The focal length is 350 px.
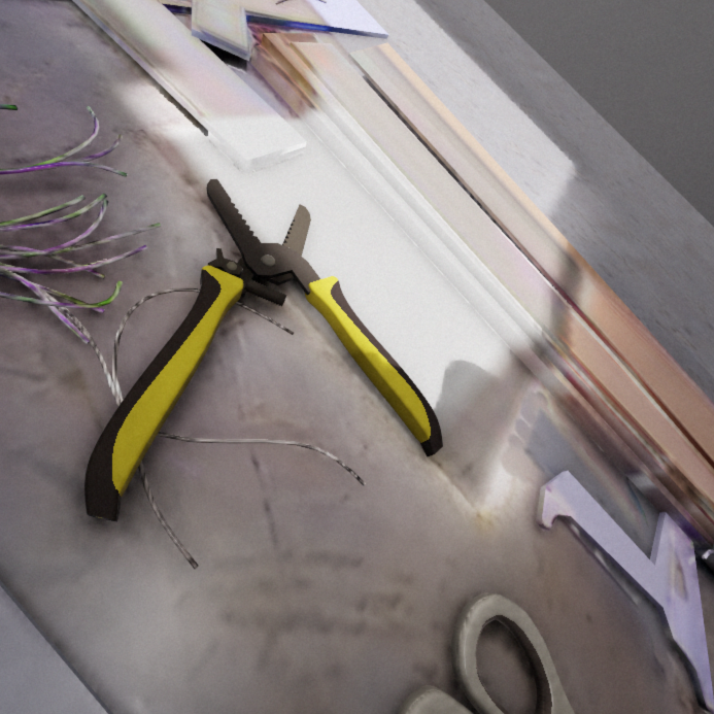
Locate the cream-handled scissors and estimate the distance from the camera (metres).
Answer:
(551, 702), 0.142 metres

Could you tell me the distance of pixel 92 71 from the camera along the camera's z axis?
20.0 cm

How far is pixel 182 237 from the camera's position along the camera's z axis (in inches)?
6.91

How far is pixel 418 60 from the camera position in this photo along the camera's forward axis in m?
0.435

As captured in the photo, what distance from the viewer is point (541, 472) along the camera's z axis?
20.8cm

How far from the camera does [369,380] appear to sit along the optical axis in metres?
0.185

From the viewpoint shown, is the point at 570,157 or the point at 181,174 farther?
the point at 570,157

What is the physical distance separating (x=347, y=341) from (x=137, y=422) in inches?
3.92

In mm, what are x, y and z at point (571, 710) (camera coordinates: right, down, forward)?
(86, 143, 143)

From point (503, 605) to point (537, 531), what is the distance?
0.168 feet

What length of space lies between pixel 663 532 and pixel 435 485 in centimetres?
16.8

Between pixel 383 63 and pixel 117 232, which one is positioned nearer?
pixel 117 232

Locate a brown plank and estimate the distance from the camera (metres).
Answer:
(450, 192), 0.270 metres

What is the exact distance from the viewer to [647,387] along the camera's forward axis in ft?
0.827

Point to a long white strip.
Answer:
[241, 136]

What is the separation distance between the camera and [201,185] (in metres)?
0.196

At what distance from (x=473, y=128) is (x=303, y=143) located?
10.58 inches

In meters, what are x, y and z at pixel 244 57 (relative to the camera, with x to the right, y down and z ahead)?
(-0.083, -0.222, 0.256)

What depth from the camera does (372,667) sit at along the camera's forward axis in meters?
0.128

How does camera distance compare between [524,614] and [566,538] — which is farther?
[566,538]
